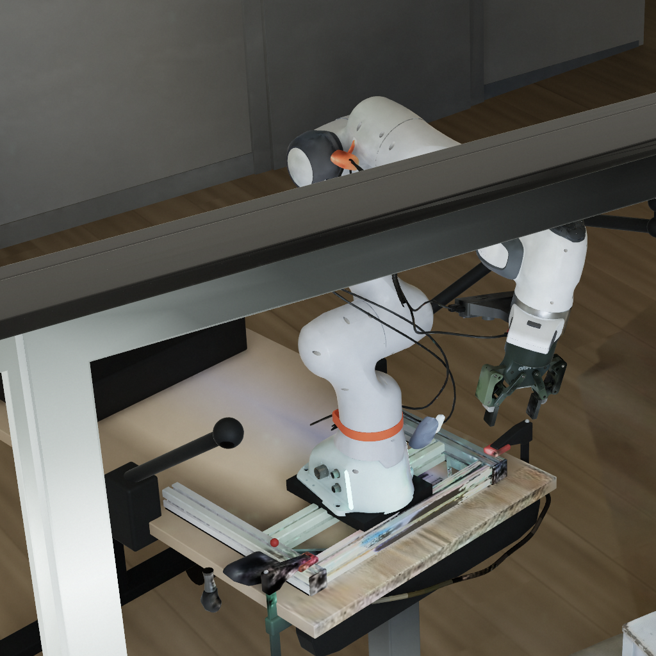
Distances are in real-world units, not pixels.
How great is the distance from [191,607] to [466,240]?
9.838ft

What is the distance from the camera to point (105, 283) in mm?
1432

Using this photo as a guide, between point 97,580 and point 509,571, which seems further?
point 509,571

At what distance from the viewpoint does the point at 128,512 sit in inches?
134.82

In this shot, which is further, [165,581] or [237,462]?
[165,581]

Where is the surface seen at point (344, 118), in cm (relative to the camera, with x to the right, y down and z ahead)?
(2.7, -34.0, 309.9)

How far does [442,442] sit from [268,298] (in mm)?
2084

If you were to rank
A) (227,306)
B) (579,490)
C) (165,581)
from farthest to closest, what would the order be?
(579,490), (165,581), (227,306)

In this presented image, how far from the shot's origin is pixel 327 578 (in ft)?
10.705

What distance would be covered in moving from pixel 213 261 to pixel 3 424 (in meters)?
2.408

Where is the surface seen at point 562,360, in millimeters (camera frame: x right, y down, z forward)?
(357, 49, 2906)

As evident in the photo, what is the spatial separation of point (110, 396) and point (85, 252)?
2.315 m

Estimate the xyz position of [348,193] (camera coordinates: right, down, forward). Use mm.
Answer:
(16, -109, 1554)

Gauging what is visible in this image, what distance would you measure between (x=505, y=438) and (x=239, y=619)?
113.4 cm

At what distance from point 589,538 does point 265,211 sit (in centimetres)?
324.5

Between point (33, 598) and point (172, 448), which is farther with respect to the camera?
point (33, 598)

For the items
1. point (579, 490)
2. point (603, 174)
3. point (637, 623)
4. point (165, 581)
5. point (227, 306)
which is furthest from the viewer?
point (579, 490)

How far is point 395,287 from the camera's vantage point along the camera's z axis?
299.3cm

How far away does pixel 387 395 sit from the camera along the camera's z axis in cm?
326.6

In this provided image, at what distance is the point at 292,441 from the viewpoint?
3.682 m

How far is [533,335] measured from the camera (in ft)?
9.067

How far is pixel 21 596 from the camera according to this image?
454.2 centimetres

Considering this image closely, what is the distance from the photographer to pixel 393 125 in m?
2.952
